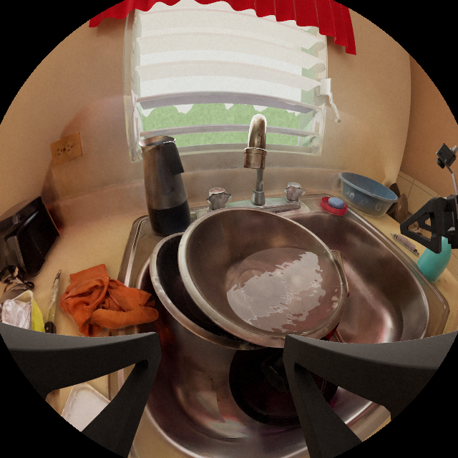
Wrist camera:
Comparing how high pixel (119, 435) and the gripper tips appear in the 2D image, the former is lower.
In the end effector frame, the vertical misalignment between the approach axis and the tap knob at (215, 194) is 5.9 inches up.
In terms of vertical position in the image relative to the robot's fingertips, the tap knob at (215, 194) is further up.
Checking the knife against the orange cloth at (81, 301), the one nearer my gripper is the orange cloth.
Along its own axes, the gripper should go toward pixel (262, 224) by 3.0 inches right and 3.3 inches up.
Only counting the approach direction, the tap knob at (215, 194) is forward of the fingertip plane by 11.8 inches.
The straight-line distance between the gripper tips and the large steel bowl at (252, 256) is 11.4 inches.
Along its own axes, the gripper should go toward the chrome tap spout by 1.2 inches right and 5.6 inches up.
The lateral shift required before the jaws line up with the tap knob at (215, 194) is 1.1 inches left.
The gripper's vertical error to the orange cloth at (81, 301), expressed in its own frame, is 1.7 inches down.
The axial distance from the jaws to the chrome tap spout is 3.6 inches.
